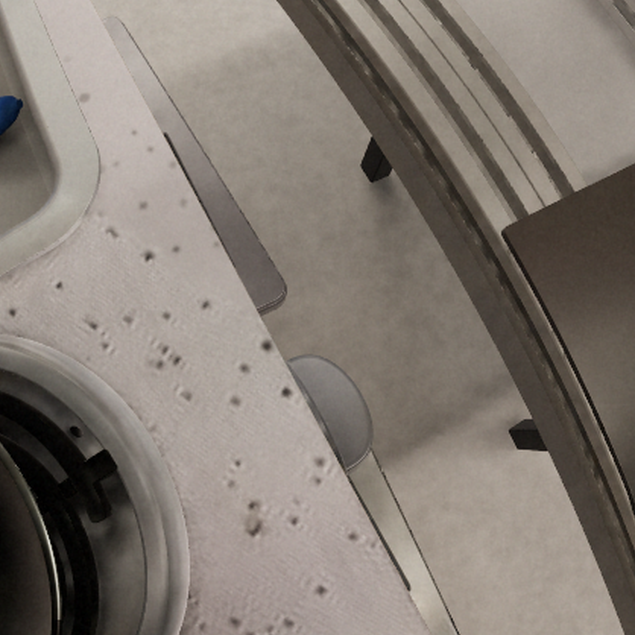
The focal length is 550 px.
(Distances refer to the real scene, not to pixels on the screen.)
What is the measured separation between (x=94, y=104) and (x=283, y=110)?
2.365 feet

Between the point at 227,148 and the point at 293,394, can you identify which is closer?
the point at 293,394

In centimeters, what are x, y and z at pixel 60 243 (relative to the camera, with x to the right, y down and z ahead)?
(-8.2, -2.5, 16.3)

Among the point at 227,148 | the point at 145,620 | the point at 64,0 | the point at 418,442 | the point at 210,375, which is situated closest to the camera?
the point at 145,620

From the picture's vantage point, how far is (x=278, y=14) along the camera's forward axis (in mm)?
887

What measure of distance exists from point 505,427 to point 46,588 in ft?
2.50

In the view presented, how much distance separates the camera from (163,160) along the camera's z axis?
172 mm

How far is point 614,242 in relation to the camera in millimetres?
151

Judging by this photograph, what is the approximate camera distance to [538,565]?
2.458 ft

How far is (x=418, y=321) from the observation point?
0.80 m

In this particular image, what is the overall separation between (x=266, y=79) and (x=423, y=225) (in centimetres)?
34.9

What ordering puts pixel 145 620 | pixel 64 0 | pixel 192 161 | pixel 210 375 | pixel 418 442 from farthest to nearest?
pixel 418 442 > pixel 192 161 > pixel 64 0 > pixel 210 375 > pixel 145 620

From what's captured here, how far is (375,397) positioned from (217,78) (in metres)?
0.57

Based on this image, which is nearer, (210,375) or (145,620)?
(145,620)

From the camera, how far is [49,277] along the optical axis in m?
0.16

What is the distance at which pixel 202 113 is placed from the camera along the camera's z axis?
0.83 meters

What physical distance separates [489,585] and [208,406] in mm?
748

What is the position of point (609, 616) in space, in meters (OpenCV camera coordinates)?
(0.499, 0.486, 0.744)

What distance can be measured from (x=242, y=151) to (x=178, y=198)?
0.69m

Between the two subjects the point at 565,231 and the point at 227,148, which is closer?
the point at 565,231

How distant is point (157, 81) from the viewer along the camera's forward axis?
1.062 ft

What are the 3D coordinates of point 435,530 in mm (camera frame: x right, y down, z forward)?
(172, 305, 745)

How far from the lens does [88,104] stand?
0.569ft
